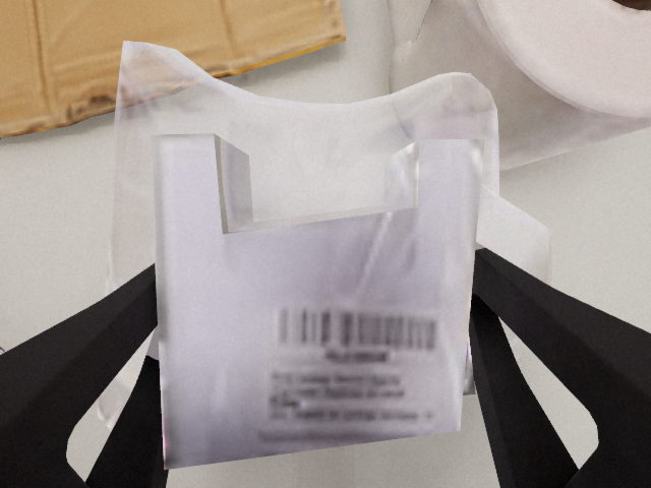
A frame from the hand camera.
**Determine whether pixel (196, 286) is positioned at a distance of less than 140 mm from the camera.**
Yes

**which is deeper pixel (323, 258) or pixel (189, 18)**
Pixel (189, 18)

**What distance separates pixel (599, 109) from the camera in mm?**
86 mm

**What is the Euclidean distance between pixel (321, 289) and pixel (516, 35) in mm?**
64 mm

